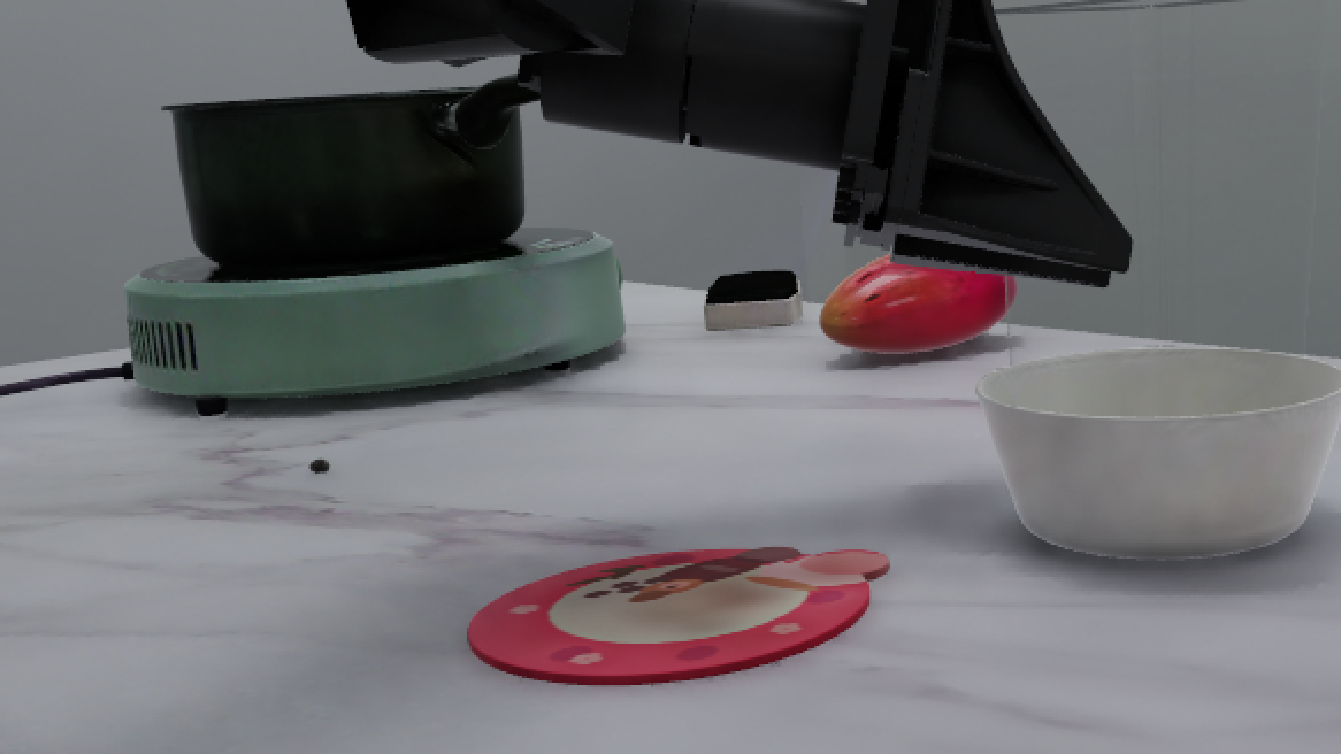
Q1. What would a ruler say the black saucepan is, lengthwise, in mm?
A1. 180

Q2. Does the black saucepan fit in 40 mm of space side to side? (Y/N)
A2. N

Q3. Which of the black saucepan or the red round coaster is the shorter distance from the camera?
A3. red round coaster

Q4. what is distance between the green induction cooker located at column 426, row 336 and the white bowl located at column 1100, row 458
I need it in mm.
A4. 455

